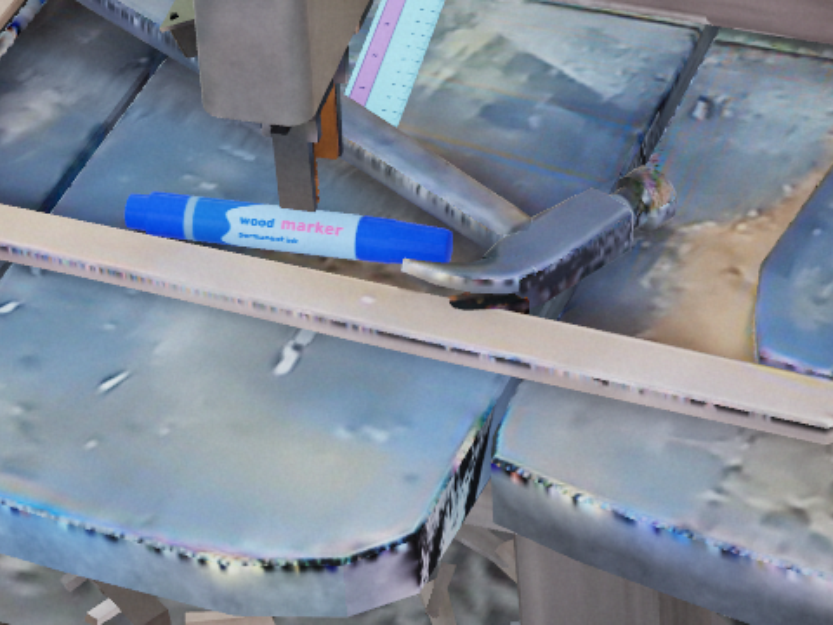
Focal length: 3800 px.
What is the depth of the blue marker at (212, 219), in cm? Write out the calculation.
Real span ≈ 10.3 cm
Opposite edges: (125, 209), (357, 237)
Span in pixels = sqrt((357 - 125)^2 + (237 - 209)^2) = 234 px
Depth = focal length * real span / span in pixels = 3800 * 10.3 / 234 = 167.3 cm
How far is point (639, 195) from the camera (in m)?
1.61
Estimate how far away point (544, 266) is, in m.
1.57
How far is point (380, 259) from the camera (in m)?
1.61
